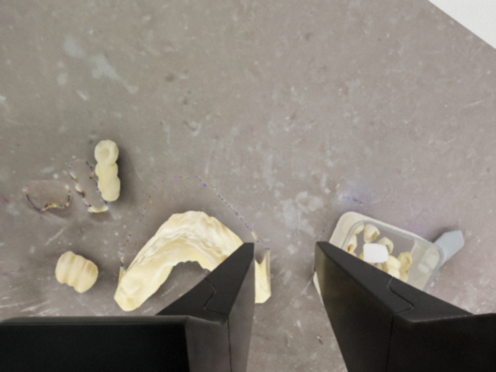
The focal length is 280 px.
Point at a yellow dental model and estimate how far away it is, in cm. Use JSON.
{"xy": [194, 244], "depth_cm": 12.6}
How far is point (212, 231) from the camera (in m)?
0.125
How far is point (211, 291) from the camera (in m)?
0.066
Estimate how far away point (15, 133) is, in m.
0.130
